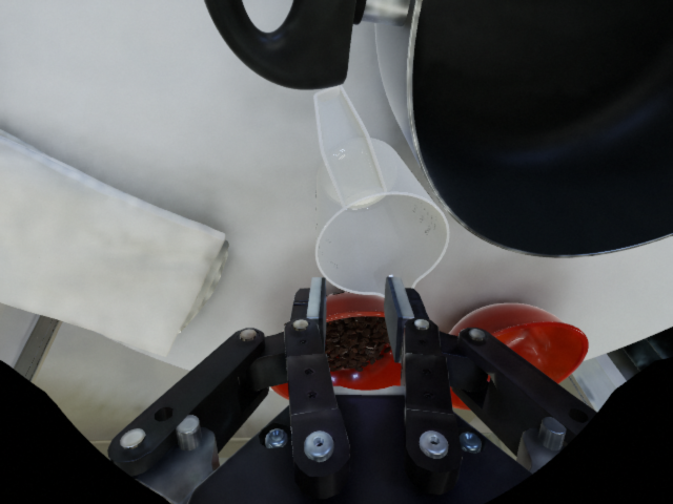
- State whether the white cloth located at (148, 290) appears left or right of the gripper.
- left
- Which one is less far from the gripper tips: the surface at (99, 216) or the clear measuring cup located at (352, 250)?
- the clear measuring cup located at (352, 250)
- Quick check: fingertips to the white cloth located at (148, 290), along the approach axis, how far?
- around 112 millimetres
- How far vertically does the surface at (476, 186) sit from the gripper's forward line, in the gripper's own frame?
- up 25 millimetres
- Give the along-axis distance from the fingertip plane to the surface at (476, 186).
- around 102 millimetres
